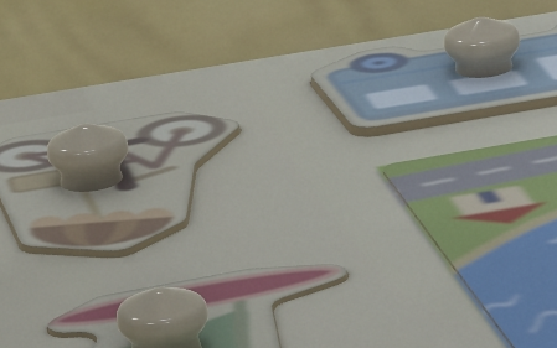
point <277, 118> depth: 24 inches
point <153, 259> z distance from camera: 22 inches
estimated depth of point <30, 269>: 22 inches
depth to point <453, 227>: 22 inches
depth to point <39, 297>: 21 inches
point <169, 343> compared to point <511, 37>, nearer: Point <169, 343>
